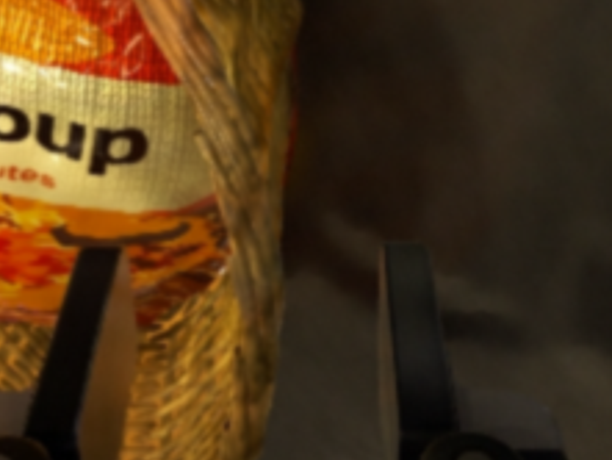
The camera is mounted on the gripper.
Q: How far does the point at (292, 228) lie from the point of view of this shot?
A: Approximately 24.4 cm.
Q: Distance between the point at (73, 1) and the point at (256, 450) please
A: Approximately 8.9 cm.
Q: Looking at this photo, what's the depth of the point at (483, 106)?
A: Approximately 19.7 cm.
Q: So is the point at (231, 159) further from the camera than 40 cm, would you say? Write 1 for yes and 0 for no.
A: 0
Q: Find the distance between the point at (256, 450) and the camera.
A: Approximately 19.1 cm.
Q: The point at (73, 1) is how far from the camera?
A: Approximately 18.8 cm.
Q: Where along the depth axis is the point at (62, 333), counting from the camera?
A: Approximately 13.2 cm.
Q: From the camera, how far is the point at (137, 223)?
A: Approximately 22.6 cm.
